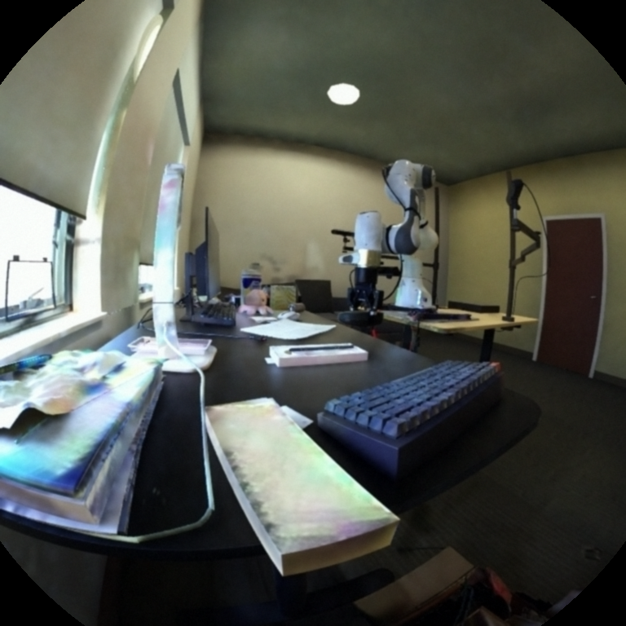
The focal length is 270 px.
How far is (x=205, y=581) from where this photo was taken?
47.6 cm

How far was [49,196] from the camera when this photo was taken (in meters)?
0.40

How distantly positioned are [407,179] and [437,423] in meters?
0.87

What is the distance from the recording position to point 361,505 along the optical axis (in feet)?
0.47

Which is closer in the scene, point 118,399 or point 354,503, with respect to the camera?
point 354,503

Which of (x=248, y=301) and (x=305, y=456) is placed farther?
(x=248, y=301)

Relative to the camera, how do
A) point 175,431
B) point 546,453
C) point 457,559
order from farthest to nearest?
point 546,453
point 457,559
point 175,431

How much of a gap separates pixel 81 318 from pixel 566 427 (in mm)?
2781

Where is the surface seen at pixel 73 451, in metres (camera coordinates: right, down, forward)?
(-0.180, 0.105, 0.123)

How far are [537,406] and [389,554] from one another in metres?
0.77

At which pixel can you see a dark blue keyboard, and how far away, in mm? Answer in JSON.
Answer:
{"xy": [421, 407], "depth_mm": 251}

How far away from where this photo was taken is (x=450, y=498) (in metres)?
0.88

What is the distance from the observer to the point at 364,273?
0.79m

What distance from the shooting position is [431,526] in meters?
0.73

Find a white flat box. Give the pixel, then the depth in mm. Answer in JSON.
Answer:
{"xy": [344, 356], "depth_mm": 565}

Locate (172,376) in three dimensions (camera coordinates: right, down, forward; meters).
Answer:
(-0.247, 0.112, 0.415)

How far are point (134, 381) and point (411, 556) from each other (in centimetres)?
100.8

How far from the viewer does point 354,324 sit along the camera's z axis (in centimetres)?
78.2

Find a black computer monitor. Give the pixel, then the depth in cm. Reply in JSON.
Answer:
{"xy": [200, 262], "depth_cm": 81.5}

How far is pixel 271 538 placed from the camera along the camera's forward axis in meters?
0.11
